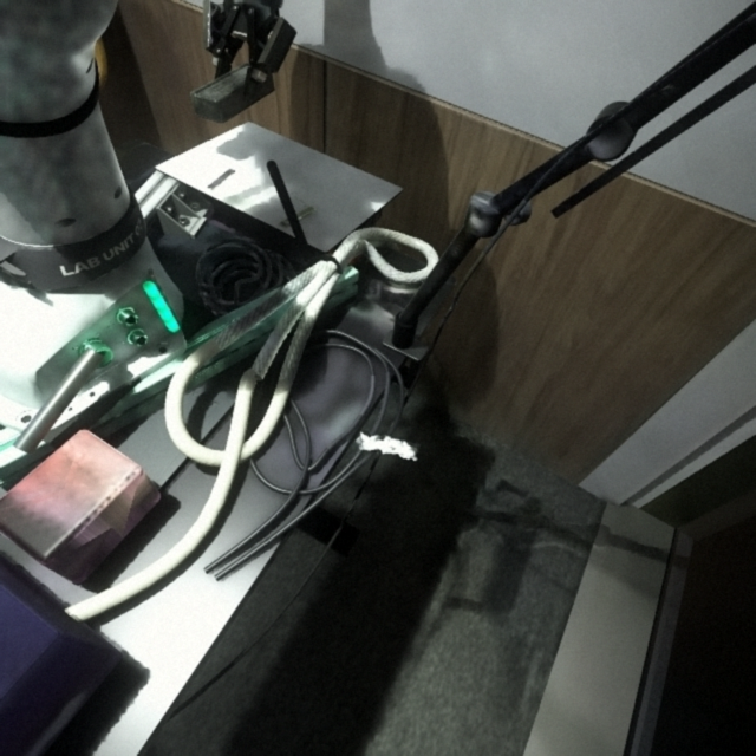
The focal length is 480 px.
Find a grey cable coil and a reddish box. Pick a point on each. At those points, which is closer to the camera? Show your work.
Grey cable coil: pixel (213, 260), depth ≈ 63.1 cm
Reddish box: pixel (96, 508), depth ≈ 37.6 cm
Compare the depths: 37.6 < 63.1
Closer to the camera: reddish box
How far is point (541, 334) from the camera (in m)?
1.120
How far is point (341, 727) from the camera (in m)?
1.056
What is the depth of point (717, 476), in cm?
117.3
